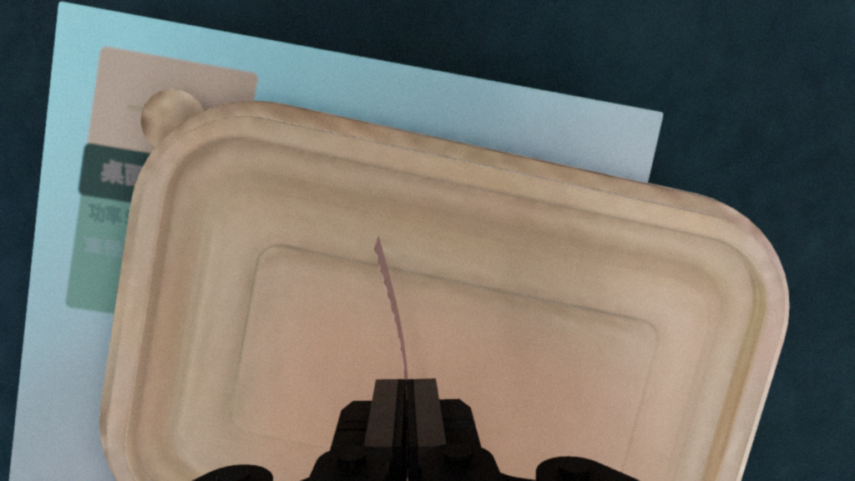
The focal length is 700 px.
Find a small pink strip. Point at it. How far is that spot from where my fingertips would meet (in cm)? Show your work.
Where the fingertips would meet: at (406, 432), depth ≈ 15.4 cm
Small pink strip: at (391, 296), depth ≈ 15.9 cm
Ahead = object depth − fingertip depth = 15.9 − 15.4 = 0.5 cm
Right of the fingertips ≈ -0.4 cm
Down from the fingertips ≈ -2.9 cm
Distance = √(ahead² + right² + down²) = √(0.5² + (-0.4)² + (-2.9)²) = 3.0 cm
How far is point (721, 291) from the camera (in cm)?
19.9
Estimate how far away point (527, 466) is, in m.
0.200
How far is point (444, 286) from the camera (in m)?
0.191
